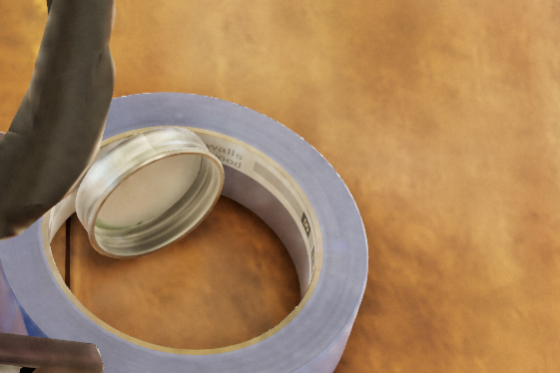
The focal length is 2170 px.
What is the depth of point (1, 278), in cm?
60.8
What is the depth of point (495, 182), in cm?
69.0
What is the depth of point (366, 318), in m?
0.651
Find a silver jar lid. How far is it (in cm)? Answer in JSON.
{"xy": [129, 220], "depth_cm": 65.1}
